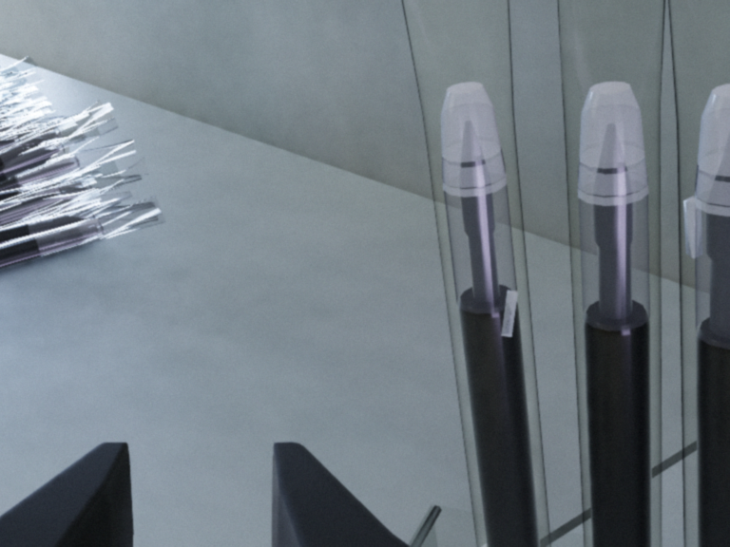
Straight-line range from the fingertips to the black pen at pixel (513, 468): 3 inches.
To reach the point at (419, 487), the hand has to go right.
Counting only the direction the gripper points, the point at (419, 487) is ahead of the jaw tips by 6 inches.
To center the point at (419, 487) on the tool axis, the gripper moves 2 inches right and 4 inches down.
